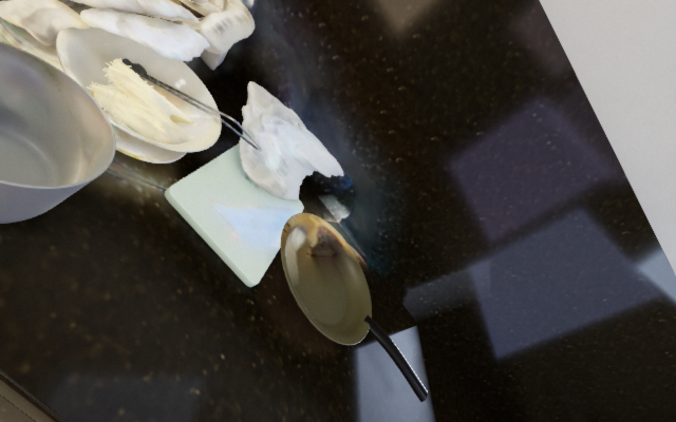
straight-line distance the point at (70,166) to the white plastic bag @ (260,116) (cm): 33.0
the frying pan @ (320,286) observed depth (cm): 64.1
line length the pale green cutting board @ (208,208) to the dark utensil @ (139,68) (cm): 23.1
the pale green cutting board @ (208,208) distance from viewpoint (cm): 49.1
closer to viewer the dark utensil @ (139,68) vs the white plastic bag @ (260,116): dark utensil
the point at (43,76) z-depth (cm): 31.7
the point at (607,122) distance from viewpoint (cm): 65.7
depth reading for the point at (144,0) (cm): 39.0
